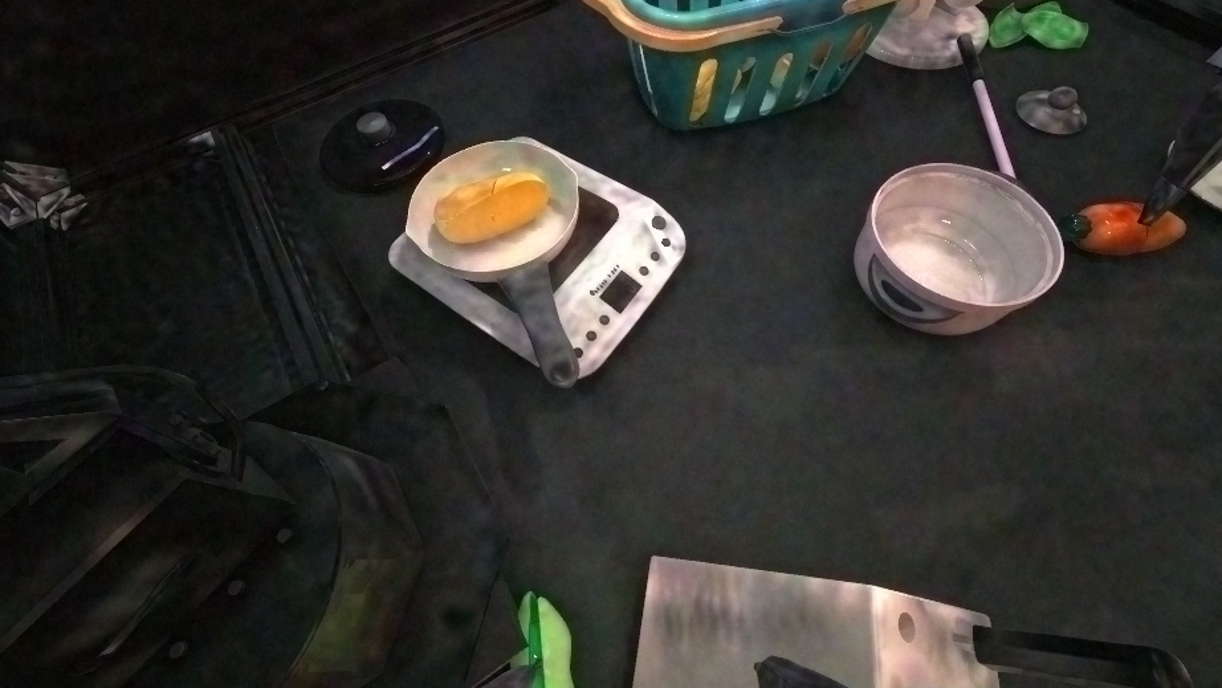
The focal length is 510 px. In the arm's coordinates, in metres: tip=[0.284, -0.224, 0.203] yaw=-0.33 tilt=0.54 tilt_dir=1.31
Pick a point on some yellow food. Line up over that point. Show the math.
Yellow food: pixel (477, 223)
Spot straight below the gripper: (649, 631)
Gap right in the picture: about -0.110 m
Gap up in the picture: about 0.236 m
Picture right, in the arm's axes = (cos(yaw), sin(yaw)) = (cos(-0.33), sin(-0.33)) = (0.946, -0.324)
Picture up, in the arm's axes = (-sin(yaw), cos(yaw)) = (0.324, 0.946)
Move = gap right * picture right + gap up * picture up = -0.110 * (0.946, -0.324) + 0.236 * (0.324, 0.946) = (-0.028, 0.259) m
Goal = tip + move = (0.284, -0.224) + (-0.028, 0.259) = (0.256, 0.035) m
Distance to move = sqrt((-0.028)^2 + 0.259^2) = 0.261 m
Already lined up (within 0.02 m)? 0.261 >= 0.02, so no
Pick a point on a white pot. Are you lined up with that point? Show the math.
White pot: pixel (986, 233)
Spot straight below the gripper: (649, 631)
Gap right in the picture: about 0.256 m
Gap up in the picture: about 0.245 m
Picture right, in the arm's axes = (cos(yaw), sin(yaw)) = (cos(-0.33), sin(-0.33)) = (0.946, -0.324)
Picture up, in the arm's axes = (-sin(yaw), cos(yaw)) = (0.324, 0.946)
Move = gap right * picture right + gap up * picture up = 0.256 * (0.946, -0.324) + 0.245 * (0.324, 0.946) = (0.322, 0.149) m
Goal = tip + move = (0.284, -0.224) + (0.322, 0.149) = (0.606, -0.075) m
Distance to move = sqrt(0.322^2 + 0.149^2) = 0.355 m
Lined up (within 0.02 m)? 0.355 >= 0.02, so no
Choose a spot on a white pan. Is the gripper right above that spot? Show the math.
White pan: pixel (512, 264)
Spot straight below the gripper: (649, 631)
Gap right in the picture: about -0.090 m
Gap up in the picture: about 0.217 m
Picture right, in the arm's axes = (cos(yaw), sin(yaw)) = (cos(-0.33), sin(-0.33)) = (0.946, -0.324)
Picture up, in the arm's axes = (-sin(yaw), cos(yaw)) = (0.324, 0.946)
Move = gap right * picture right + gap up * picture up = -0.090 * (0.946, -0.324) + 0.217 * (0.324, 0.946) = (-0.015, 0.234) m
Goal = tip + move = (0.284, -0.224) + (-0.015, 0.234) = (0.269, 0.010) m
Distance to move = sqrt((-0.015)^2 + 0.234^2) = 0.234 m
Lined up (within 0.02 m)? 0.234 >= 0.02, so no
